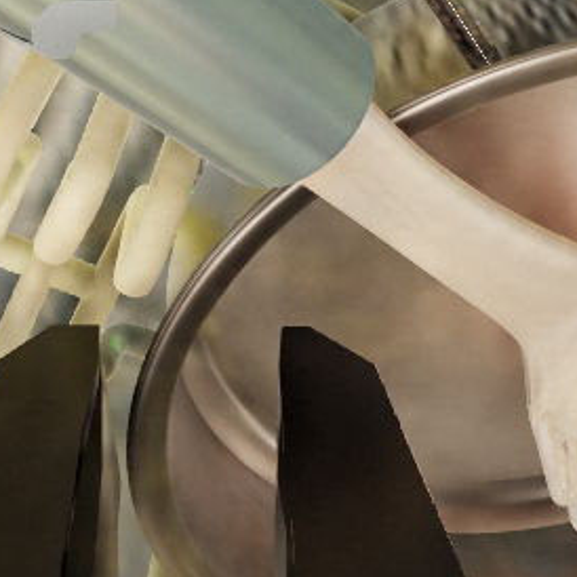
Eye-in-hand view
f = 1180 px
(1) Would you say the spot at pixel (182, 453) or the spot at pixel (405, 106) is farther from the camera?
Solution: spot at pixel (182, 453)
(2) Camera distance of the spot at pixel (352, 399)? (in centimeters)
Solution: 10.9
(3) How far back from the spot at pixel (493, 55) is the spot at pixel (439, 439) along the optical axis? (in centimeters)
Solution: 7.1
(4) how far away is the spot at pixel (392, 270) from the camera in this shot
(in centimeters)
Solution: 14.5
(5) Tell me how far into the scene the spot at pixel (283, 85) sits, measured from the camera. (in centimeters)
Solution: 7.6
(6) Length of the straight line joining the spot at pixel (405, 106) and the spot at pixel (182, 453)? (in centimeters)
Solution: 5.8
